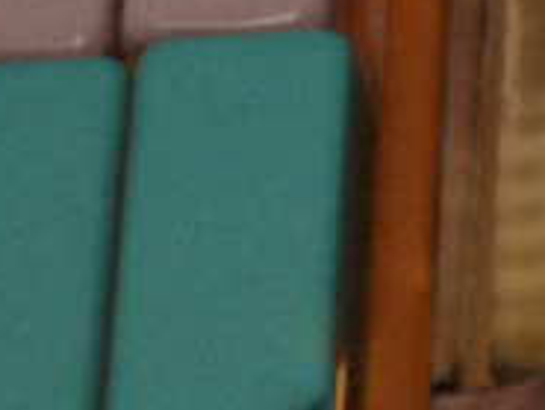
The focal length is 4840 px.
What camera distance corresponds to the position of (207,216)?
3.517 feet

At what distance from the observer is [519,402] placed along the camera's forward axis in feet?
4.29

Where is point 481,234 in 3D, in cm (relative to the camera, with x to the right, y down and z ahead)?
(5.9, 0.8, 136.2)

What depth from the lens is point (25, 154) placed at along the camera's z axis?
1.10 meters

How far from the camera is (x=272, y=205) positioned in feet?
3.51

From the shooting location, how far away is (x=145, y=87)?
3.591 ft

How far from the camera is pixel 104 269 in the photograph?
107.8 centimetres

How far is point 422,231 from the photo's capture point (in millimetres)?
1075

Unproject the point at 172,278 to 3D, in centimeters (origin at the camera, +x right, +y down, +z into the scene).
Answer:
(-2.2, 1.6, 106.6)

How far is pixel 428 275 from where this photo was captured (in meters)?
1.07

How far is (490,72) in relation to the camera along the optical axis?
1381 mm
